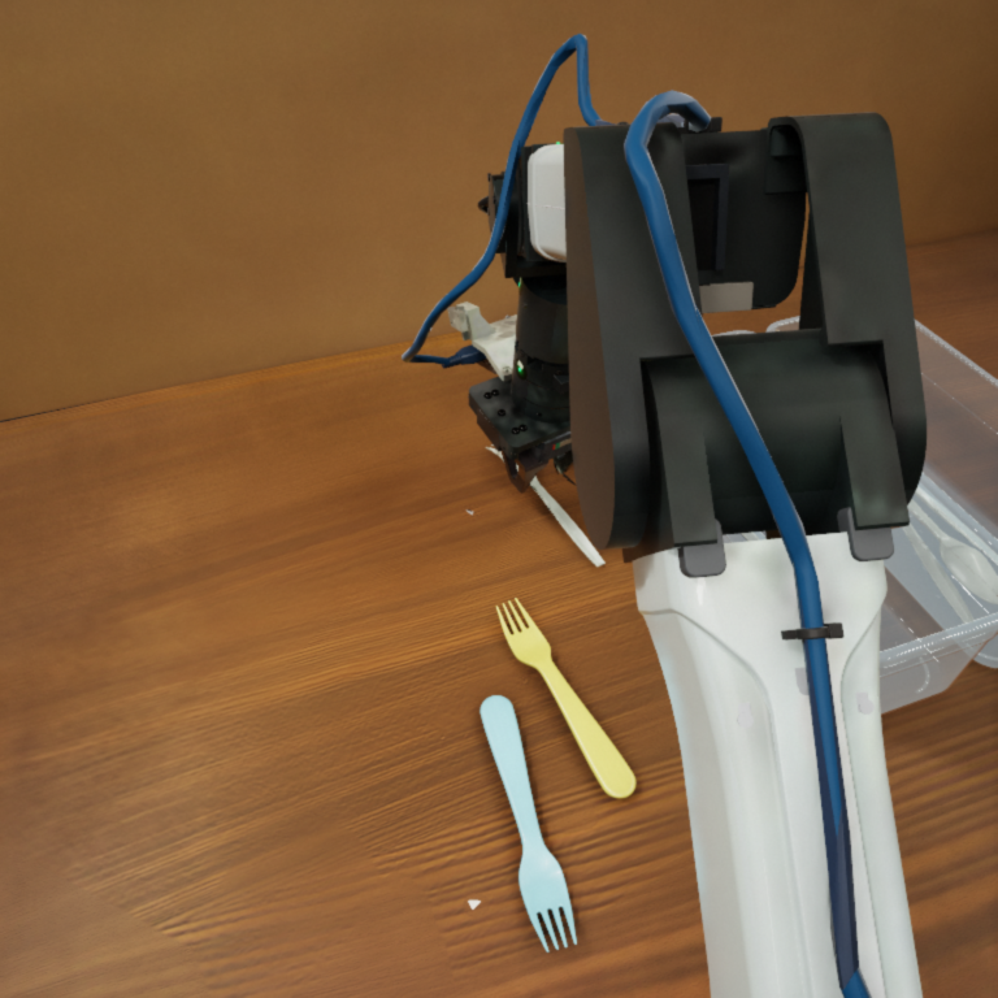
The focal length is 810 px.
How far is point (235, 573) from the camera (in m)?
0.62
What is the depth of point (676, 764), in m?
0.50
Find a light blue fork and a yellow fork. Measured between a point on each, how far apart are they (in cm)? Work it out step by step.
Light blue fork: at (542, 886), depth: about 44.9 cm
Yellow fork: at (610, 780), depth: about 48.9 cm
Gap in the image plane: about 6.3 cm
Depth gap = 48.9 - 44.9 = 4.0 cm
Total distance = sqrt(gap in the image plane^2 + depth gap^2) = sqrt(6.3^2 + 4.0^2) = 7.5 cm
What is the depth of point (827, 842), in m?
0.21
